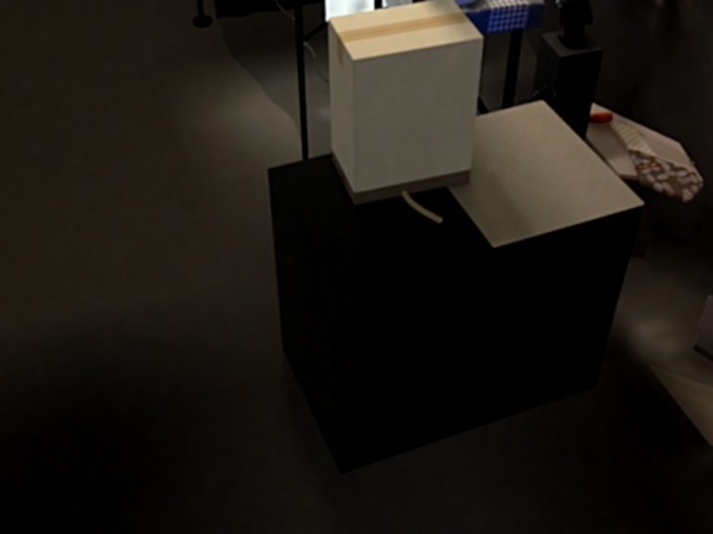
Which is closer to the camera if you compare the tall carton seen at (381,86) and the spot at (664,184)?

The tall carton seen at (381,86).

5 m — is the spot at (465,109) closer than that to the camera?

Yes.

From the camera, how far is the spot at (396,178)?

About 2.34 m.

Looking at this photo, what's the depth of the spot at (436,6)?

About 2.24 m.

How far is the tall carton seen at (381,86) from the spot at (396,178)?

About 0.28 m.

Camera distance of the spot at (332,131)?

About 2.41 m.

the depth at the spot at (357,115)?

About 2.18 m.

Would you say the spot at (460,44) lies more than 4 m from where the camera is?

No.

